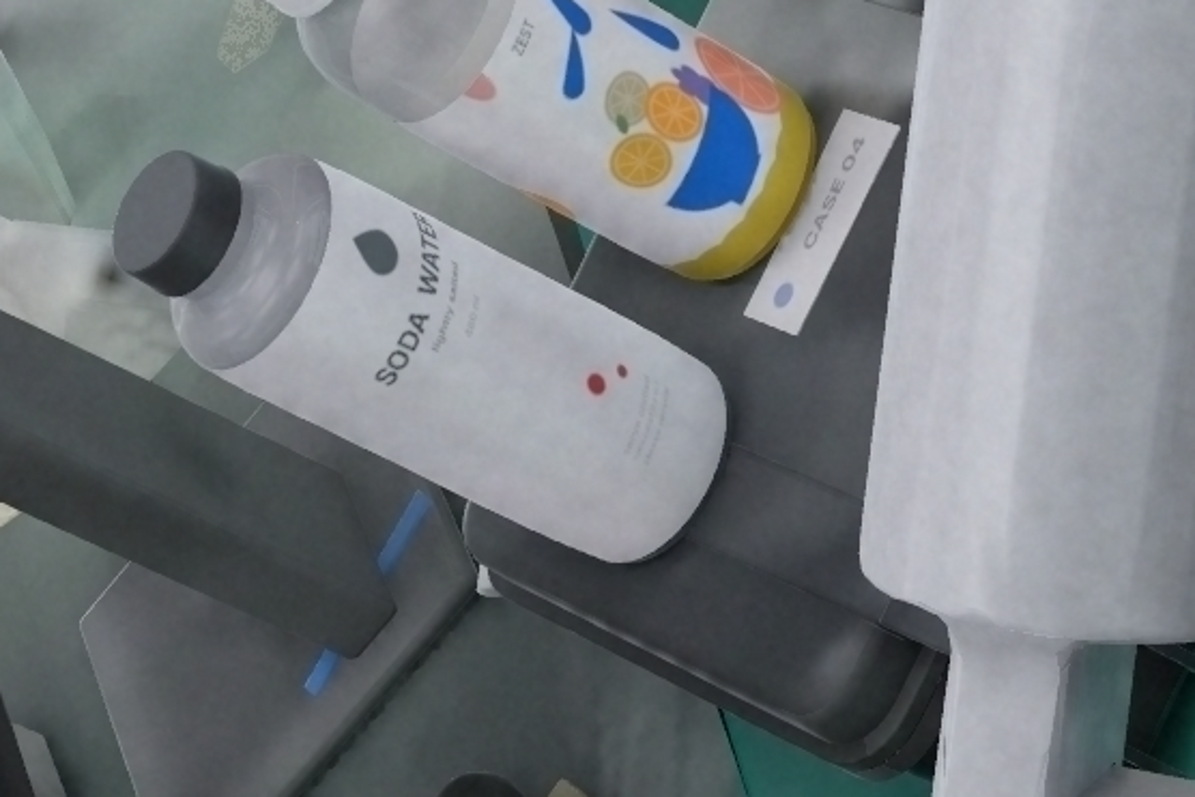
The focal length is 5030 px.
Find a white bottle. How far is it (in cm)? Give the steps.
Position in the image: (295, 288)
Edge pixels: (405, 468), (510, 258)
Span in the image = √((510 − 405)² + (468 − 258)²) = 235 px
Real span ≈ 6.5 cm
Depth = focal length × real span / span in the image = 5030 × 6.5 / 235 = 139.1 cm
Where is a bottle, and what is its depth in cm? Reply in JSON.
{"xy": [407, 35], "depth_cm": 137.7}
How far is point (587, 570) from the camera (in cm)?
147.2
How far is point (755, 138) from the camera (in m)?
1.444
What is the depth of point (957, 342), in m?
0.889
